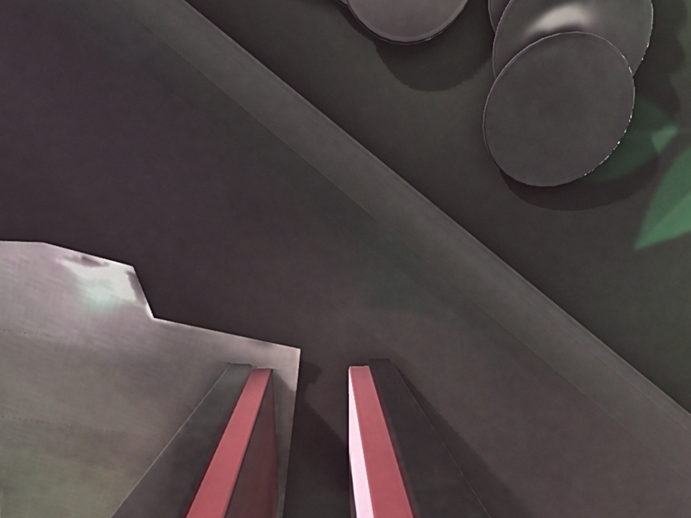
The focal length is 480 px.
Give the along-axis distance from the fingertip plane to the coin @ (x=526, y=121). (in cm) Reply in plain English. Still 2.0 cm.
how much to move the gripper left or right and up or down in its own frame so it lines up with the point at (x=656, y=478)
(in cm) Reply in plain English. The sideways and vertical offset from the gripper's axis to the point at (x=656, y=478) is 6.1 cm to the right and 1.2 cm down.
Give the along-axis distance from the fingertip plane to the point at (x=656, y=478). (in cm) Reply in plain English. Still 0.5 cm.
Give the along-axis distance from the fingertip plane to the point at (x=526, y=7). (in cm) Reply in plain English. Still 1.7 cm.
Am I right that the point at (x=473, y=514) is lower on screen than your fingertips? Yes.
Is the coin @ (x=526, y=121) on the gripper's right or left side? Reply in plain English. It's right for the coin @ (x=526, y=121).
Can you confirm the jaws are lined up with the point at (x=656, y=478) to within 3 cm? No
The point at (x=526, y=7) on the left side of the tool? No
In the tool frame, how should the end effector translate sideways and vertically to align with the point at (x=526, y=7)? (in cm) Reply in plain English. The in-plane displacement from the gripper axis to the point at (x=526, y=7) amounts to 3.5 cm to the right and 6.7 cm up.
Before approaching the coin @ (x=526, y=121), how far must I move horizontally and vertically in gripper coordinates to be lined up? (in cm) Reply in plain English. Move the gripper 3.8 cm to the right and 5.0 cm up.
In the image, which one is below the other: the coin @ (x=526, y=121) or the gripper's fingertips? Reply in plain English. In the image, the gripper's fingertips are below the coin @ (x=526, y=121).
